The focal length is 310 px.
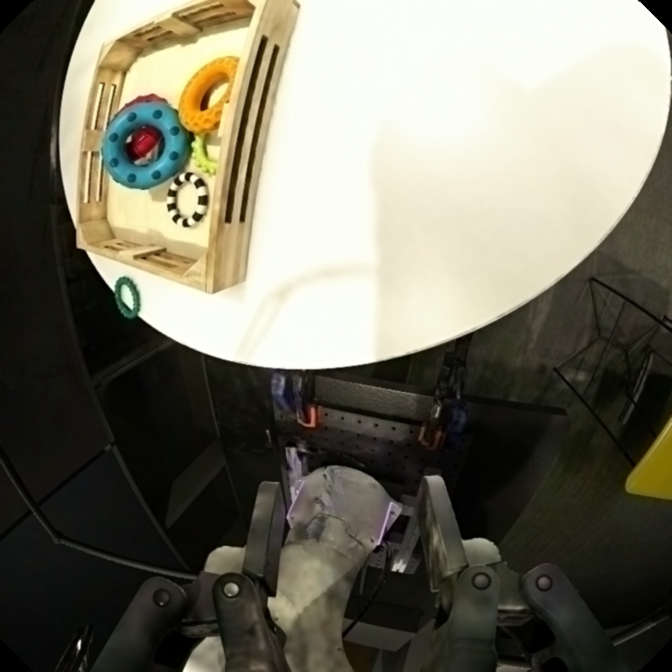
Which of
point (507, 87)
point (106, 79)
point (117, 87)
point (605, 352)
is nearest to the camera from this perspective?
point (507, 87)

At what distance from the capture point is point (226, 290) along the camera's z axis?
31.9cm

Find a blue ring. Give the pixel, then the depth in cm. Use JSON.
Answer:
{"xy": [176, 140], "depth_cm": 24.3}

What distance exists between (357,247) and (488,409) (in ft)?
0.936

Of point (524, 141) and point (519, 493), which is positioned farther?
point (519, 493)

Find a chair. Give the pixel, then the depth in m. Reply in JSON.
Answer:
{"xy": [654, 463], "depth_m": 0.474}

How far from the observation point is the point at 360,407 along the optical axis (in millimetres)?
442

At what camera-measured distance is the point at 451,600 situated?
2.45 inches

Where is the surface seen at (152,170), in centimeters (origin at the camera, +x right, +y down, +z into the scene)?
(-19.0, -17.1, 25.1)

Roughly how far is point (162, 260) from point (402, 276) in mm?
250

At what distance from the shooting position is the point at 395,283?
0.256m

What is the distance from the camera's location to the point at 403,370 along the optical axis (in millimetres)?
671

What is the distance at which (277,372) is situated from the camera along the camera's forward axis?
16.06 inches

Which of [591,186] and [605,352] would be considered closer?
[591,186]

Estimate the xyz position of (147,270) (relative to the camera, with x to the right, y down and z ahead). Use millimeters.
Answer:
(-197, -68, 279)

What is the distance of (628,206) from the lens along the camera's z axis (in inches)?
6.20

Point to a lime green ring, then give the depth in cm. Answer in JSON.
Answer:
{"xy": [201, 154], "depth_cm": 25.7}

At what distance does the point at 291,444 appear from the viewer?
18.61 inches

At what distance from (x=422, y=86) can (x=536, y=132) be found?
9.7 cm

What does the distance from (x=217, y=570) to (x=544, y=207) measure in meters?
0.285
